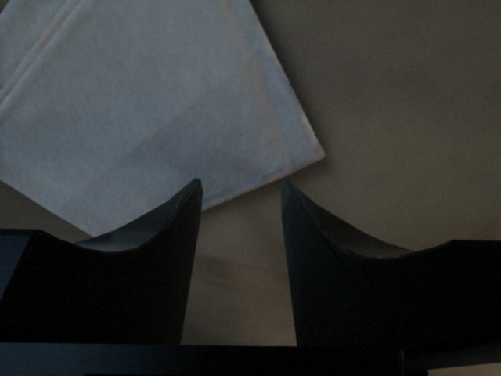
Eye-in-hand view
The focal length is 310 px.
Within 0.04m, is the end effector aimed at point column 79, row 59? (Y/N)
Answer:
N
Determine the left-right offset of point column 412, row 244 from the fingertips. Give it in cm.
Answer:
About 11.9cm to the right, I think.
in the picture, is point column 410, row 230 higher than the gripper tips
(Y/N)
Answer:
N.
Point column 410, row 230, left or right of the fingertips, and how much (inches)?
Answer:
4.4in to the right, roughly.
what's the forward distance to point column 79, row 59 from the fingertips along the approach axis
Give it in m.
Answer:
Approximately 0.027m.
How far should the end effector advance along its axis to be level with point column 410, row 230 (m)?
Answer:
0.010m in the pointing direction.
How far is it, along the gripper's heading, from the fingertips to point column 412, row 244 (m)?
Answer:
Approx. 0.007m.
